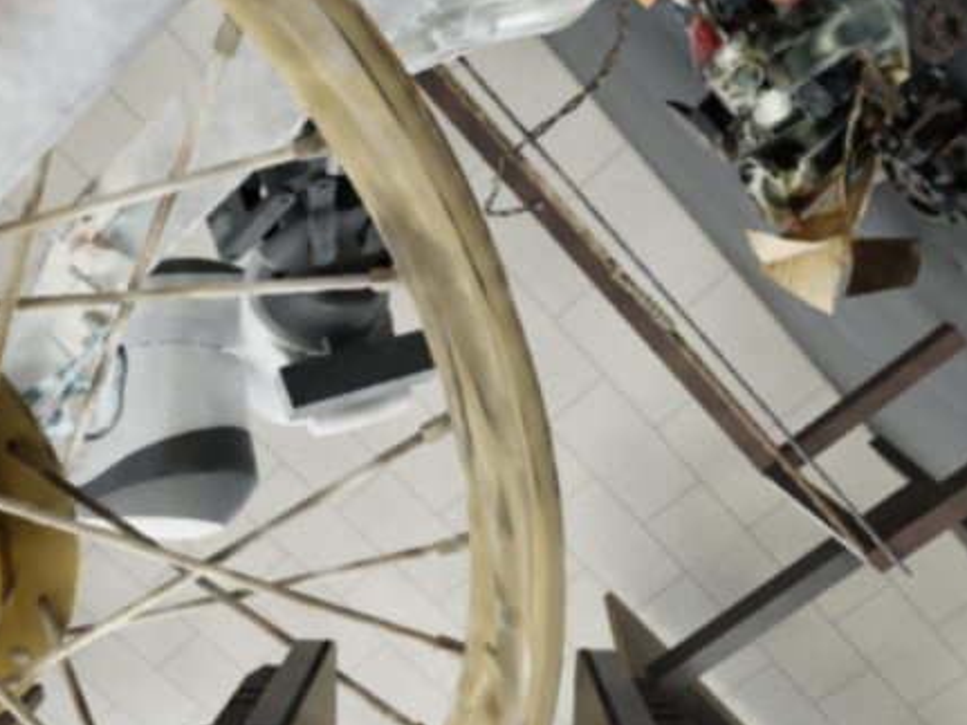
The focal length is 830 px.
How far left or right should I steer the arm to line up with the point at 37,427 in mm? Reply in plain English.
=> The left/right displacement of the point at 37,427 relative to the tool tip is 100 millimeters left.
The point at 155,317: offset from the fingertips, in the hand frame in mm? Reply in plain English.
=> The arm brings its fingertips to the point at 155,317 by translating the gripper 194 millimeters left, 77 millimeters up and 378 millimeters forward.
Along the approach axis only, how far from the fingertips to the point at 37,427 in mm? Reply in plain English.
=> The forward distance from the fingertips along the gripper's axis to the point at 37,427 is 53 millimeters.
